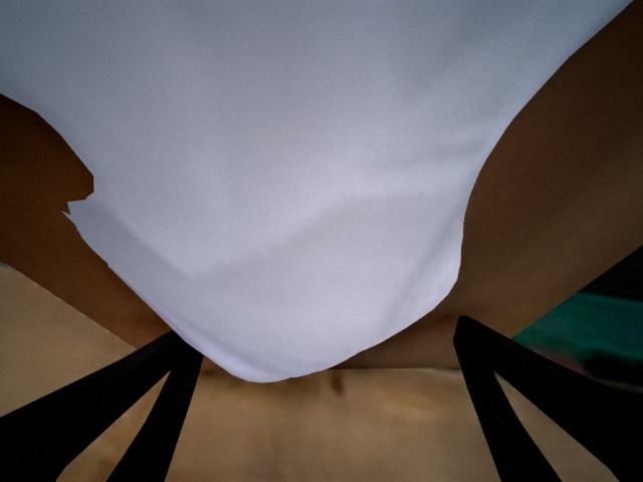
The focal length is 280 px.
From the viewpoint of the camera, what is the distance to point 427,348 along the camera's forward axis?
5.54 inches

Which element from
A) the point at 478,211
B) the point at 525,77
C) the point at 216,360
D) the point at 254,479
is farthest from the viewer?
the point at 254,479

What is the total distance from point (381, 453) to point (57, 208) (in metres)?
0.165

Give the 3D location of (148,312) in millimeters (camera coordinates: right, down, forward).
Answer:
(-65, 27, 106)

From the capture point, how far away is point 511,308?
0.106 metres

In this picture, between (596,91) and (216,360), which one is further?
(216,360)

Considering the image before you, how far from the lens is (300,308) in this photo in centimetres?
7.7

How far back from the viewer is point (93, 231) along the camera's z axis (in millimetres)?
67

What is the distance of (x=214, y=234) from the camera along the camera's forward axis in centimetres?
6.0

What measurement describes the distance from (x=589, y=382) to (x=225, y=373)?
16.2cm

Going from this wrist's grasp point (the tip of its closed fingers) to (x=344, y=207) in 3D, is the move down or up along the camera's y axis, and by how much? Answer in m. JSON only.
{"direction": "up", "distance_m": 0.041}

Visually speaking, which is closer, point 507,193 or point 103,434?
point 507,193

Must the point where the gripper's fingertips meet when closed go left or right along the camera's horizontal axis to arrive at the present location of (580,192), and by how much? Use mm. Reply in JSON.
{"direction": "right", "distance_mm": 54}

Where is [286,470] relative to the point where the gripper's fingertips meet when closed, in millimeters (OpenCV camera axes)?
(-20, 77, 26)

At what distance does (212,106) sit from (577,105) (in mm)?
59

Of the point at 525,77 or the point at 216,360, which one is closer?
the point at 525,77

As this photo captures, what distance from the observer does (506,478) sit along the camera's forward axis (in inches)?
3.26

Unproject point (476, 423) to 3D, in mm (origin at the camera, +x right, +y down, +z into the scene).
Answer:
(82, 97, 150)

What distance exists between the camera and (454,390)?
6.30 inches

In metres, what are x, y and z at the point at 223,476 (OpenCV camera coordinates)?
(-0.047, 0.114, 0.137)

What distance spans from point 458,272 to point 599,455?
0.153ft

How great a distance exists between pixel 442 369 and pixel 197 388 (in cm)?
14.3

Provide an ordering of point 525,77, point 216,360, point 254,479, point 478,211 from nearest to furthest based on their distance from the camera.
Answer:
point 525,77 < point 478,211 < point 216,360 < point 254,479

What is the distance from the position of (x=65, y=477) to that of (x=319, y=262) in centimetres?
18.0

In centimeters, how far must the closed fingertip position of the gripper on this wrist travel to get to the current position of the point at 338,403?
7.1

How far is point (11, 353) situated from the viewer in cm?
17.4

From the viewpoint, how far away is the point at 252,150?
46mm
